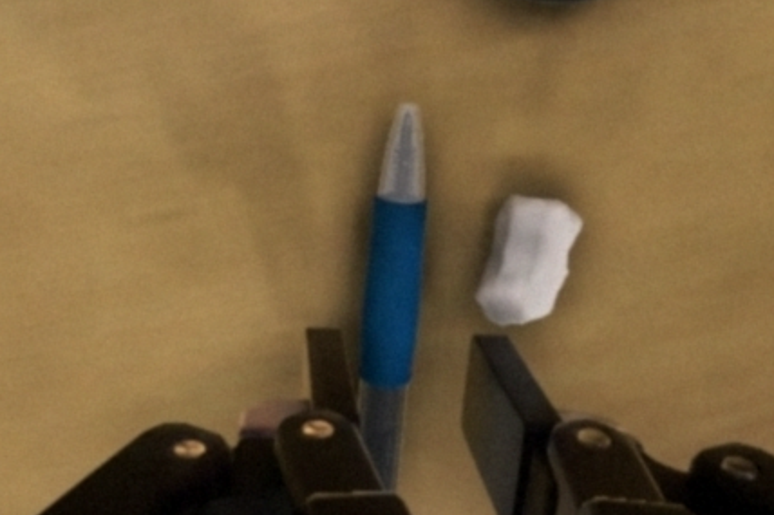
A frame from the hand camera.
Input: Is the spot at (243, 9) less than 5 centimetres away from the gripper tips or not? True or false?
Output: false
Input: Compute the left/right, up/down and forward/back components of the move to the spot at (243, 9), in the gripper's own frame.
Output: left: 3.1 centimetres, then up: 7.0 centimetres, then forward: 1.4 centimetres
